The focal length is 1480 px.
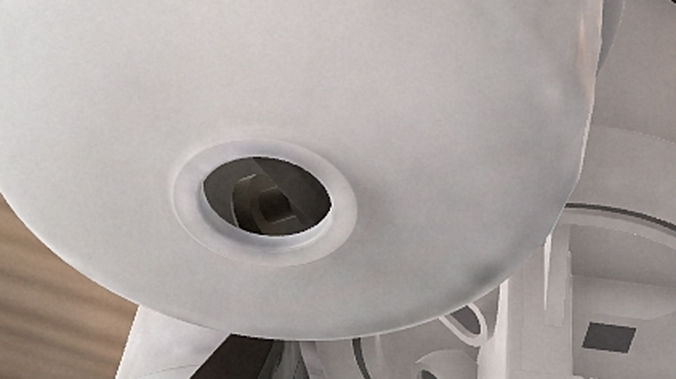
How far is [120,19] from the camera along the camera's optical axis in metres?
0.09

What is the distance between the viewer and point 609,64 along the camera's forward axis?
149 mm

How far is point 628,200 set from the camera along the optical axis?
0.13 m

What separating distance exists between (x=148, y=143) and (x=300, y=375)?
6.0 cm

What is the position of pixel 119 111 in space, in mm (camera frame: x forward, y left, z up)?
(96, 14, 5)

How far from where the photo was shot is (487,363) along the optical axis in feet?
0.47

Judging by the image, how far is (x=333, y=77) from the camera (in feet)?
0.30

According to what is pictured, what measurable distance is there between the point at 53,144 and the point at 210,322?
21 millimetres

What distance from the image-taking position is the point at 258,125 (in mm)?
93

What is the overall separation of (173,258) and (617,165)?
46 millimetres

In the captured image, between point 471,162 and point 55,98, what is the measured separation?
0.088 feet

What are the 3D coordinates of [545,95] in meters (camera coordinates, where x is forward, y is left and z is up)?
(0.094, -0.013, 0.006)

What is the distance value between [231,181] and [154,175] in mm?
28

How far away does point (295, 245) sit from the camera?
10.1cm

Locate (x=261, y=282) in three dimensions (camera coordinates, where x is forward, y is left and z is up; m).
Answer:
(0.105, 0.005, -0.006)

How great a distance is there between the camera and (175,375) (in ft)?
0.56

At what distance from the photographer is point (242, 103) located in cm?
9.3
